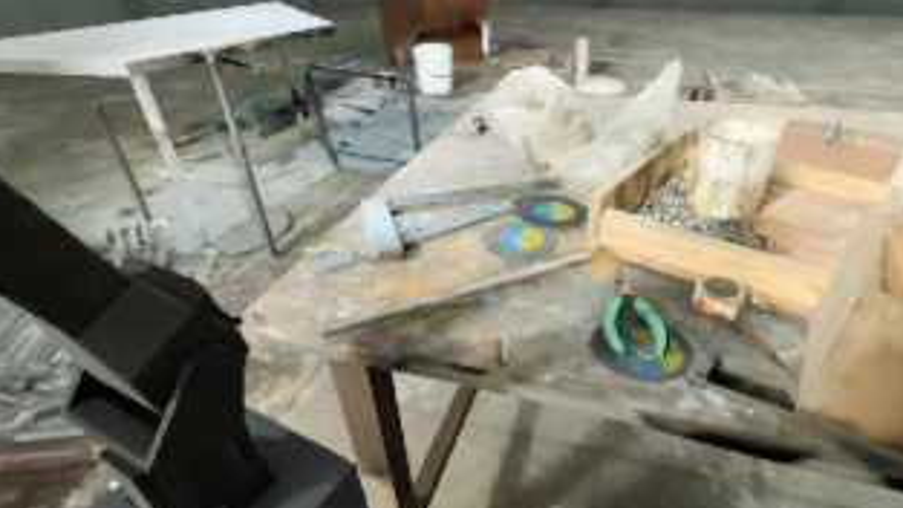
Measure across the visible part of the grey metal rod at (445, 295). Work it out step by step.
True span ≈ 31.1 cm
Opposite edges: (323, 330), (594, 254)
Apparent span = sqrt((594 - 323)^2 + (330 - 254)^2) = 281 px
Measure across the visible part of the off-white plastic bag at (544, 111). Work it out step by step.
True span ≈ 12.2 cm
Opposite edges: (513, 144), (570, 86)
Apparent span = sqrt((570 - 513)^2 + (144 - 86)^2) = 81 px
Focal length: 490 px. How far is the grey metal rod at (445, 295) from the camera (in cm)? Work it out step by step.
Distance = focal length * true span / apparent span = 490 * 31.1 / 281 = 54.2 cm
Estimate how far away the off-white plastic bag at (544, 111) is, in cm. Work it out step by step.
Distance = focal length * true span / apparent span = 490 * 12.2 / 81 = 73.8 cm
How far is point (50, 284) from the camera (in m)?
0.210
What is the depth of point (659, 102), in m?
0.745
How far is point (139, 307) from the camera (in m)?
0.241
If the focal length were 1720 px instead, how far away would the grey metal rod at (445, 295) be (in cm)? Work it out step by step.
Distance = focal length * true span / apparent span = 1720 * 31.1 / 281 = 190.4 cm
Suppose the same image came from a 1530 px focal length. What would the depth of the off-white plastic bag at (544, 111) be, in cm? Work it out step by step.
Distance = focal length * true span / apparent span = 1530 * 12.2 / 81 = 230.4 cm
